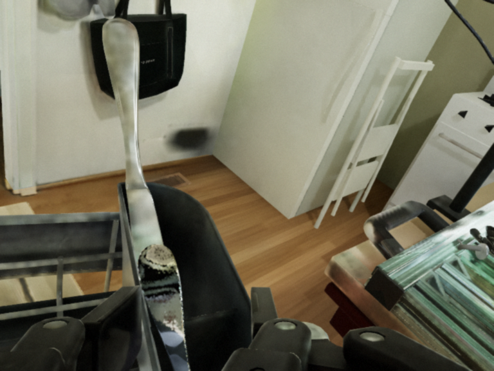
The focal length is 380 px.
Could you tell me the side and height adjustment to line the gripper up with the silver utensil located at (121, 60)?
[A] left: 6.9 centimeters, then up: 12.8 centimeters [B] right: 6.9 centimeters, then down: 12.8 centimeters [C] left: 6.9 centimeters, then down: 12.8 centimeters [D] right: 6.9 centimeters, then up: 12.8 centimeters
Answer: [A]
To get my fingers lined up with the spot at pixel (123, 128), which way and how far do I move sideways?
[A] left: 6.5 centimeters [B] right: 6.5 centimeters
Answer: [A]
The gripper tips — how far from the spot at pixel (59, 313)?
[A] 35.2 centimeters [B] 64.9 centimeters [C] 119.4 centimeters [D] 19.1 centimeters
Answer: [D]
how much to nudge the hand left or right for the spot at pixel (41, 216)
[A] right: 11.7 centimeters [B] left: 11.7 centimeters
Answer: [B]
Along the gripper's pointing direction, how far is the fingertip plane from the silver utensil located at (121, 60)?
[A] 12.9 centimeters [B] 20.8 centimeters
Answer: [A]
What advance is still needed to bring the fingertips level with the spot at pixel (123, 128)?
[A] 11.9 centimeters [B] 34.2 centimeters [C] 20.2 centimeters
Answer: [A]
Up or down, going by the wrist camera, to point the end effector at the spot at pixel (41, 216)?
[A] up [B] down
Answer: [A]
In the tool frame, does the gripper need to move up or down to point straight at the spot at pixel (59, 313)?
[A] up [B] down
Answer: [B]
